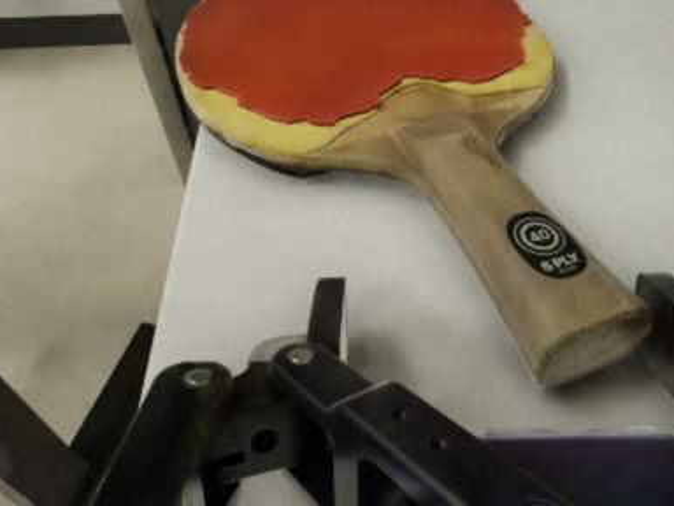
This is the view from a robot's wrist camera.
Q: Does the red ping pong paddle near (x=439, y=69) lie farther from the camera than the spot at pixel (x=332, y=299)? Return a boolean.
A: true
Q: Does the spot at pixel (x=28, y=426) lie farther from the camera than the spot at pixel (x=583, y=412)? Return a boolean.
A: true
Q: Does the spot at pixel (x=662, y=404) lie farther from the camera than the spot at pixel (x=92, y=383)? Return a boolean.
A: false
